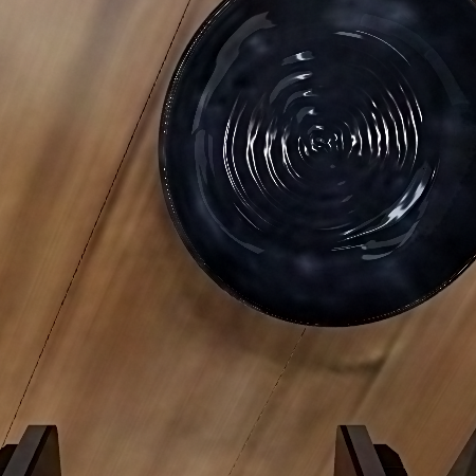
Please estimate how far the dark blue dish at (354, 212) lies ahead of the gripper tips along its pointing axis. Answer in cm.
26.2 centimeters
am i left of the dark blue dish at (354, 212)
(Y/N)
Y
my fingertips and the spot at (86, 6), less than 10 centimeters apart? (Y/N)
N
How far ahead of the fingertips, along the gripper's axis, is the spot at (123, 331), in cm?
25.4 centimeters
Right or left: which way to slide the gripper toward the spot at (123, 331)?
left
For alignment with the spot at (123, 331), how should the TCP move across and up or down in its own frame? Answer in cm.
left 5.4 centimeters, down 6.7 centimeters
